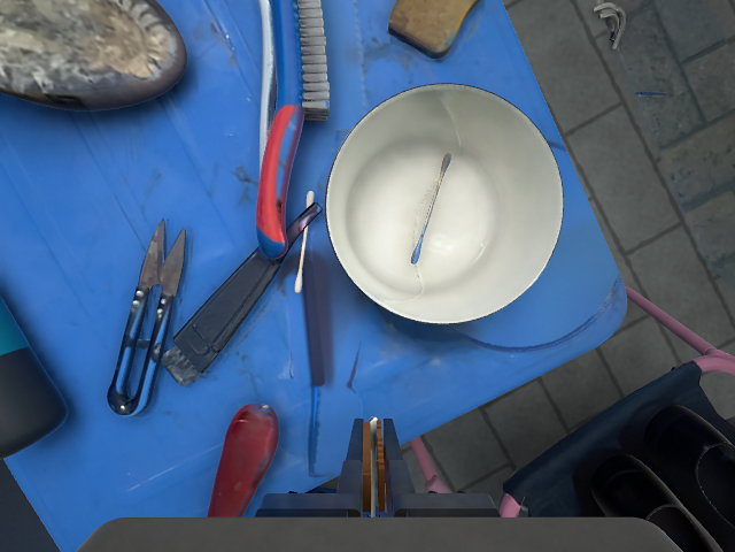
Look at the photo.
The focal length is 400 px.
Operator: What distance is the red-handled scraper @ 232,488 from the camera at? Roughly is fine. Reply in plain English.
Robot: The camera is separated from the red-handled scraper @ 232,488 by 24 centimetres.
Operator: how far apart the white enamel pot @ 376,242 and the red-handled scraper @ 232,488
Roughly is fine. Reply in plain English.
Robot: The distance of the white enamel pot @ 376,242 from the red-handled scraper @ 232,488 is about 17 centimetres.
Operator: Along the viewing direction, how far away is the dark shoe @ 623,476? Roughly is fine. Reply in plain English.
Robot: From where the picture was taken, the dark shoe @ 623,476 is about 40 centimetres away.
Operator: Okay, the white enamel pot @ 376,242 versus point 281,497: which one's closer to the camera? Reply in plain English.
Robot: Out of the white enamel pot @ 376,242 and point 281,497, closest to the camera is point 281,497.
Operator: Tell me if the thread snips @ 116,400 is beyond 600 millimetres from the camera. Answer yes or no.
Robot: no
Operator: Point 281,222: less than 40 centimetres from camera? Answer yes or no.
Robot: yes
